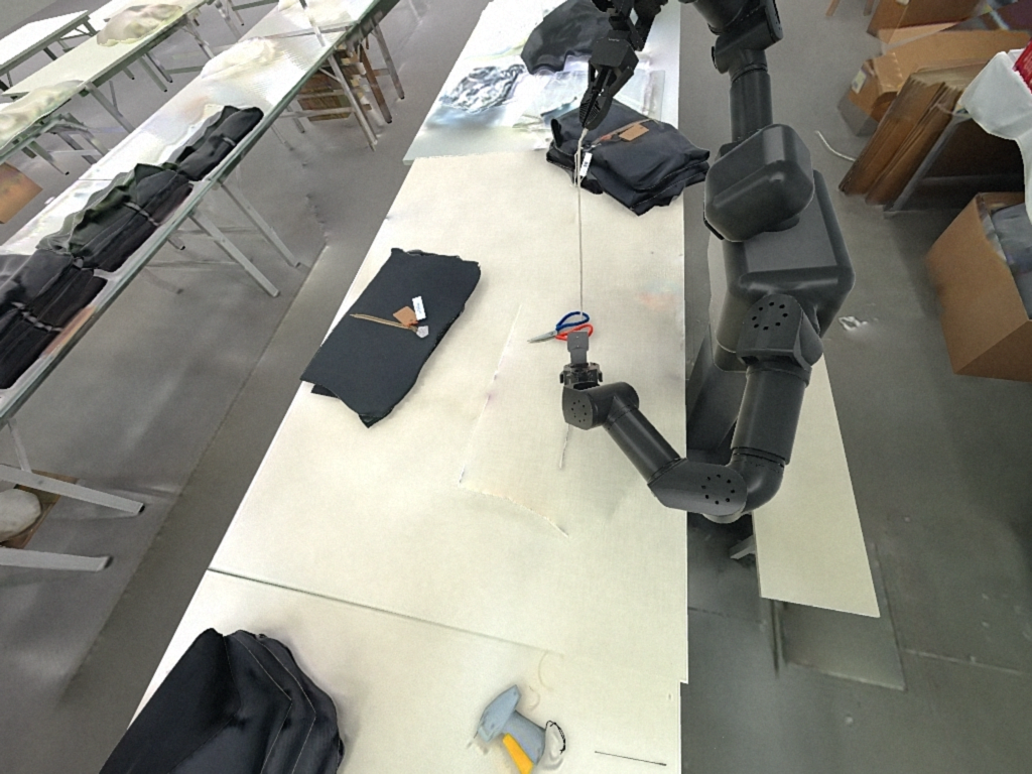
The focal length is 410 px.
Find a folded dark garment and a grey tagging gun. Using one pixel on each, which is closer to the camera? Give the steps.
Folded dark garment: pixel (386, 329), depth ≈ 132.0 cm
Grey tagging gun: pixel (530, 735), depth ≈ 76.7 cm
Compare the depths: 76.7 < 132.0
Closer: grey tagging gun
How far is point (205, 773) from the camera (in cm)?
77.3
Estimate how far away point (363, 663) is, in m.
0.894
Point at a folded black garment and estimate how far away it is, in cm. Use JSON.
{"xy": [242, 747], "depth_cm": 77.6}
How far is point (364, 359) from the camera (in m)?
1.282
